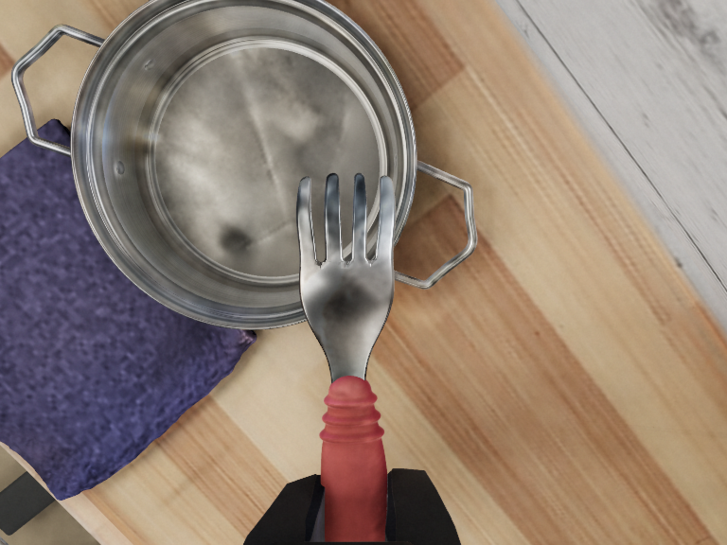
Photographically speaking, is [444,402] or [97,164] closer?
[97,164]

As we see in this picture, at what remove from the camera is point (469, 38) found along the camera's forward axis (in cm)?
16.8

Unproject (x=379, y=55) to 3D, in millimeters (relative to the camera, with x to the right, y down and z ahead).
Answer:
(5, -62, 142)

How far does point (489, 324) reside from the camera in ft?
0.610

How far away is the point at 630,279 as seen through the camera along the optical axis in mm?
181

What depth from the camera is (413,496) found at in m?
0.136

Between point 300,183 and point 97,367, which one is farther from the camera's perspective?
point 97,367

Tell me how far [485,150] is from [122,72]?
11.8 cm

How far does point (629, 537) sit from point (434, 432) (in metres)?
0.092

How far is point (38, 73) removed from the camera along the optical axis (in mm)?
177

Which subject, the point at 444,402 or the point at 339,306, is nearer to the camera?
the point at 339,306

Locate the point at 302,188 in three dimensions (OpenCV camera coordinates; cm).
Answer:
(-1.6, -2.3, 13.5)

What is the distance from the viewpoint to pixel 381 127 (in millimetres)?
172

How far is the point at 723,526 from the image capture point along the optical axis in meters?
0.197

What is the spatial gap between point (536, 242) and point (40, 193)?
0.574 ft

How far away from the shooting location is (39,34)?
0.174m

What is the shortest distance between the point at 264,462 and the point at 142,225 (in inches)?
4.00
